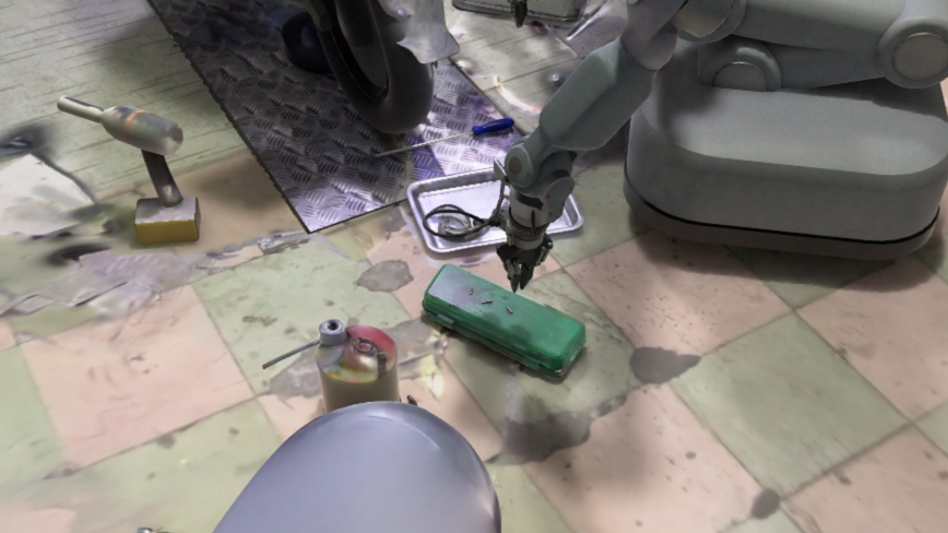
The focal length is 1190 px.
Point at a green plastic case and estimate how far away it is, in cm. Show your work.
Pixel: (448, 303)
Opposite edges: (430, 282), (577, 354)
Apparent size = √((577 - 430)² + (354 - 282)²) = 164 px
True size ≈ 29.2 cm
Depth = focal length × true size / apparent size = 1190 × 29.2 / 164 = 211.9 cm
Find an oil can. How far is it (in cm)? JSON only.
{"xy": [352, 371], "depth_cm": 177.6}
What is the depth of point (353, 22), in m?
2.300
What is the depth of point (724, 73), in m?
2.196
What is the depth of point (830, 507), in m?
1.874
